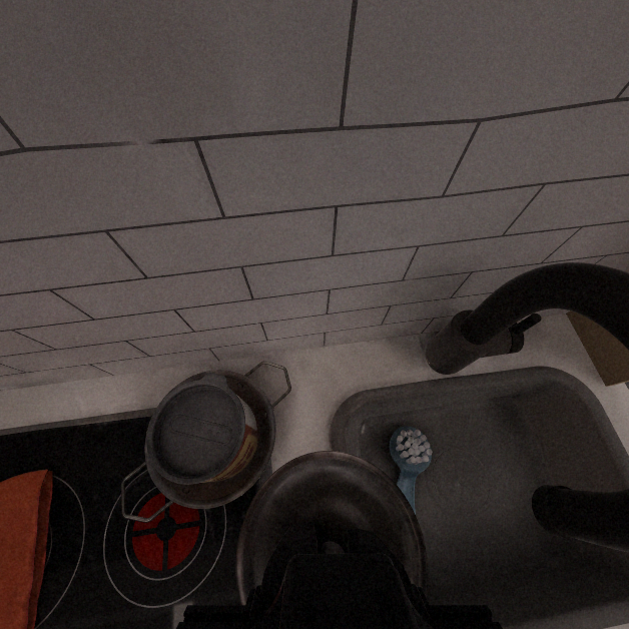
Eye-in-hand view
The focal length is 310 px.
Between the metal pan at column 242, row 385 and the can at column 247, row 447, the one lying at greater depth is the metal pan.
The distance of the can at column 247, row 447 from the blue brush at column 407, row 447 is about 16.2 cm.
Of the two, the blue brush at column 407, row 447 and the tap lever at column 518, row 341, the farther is the blue brush.
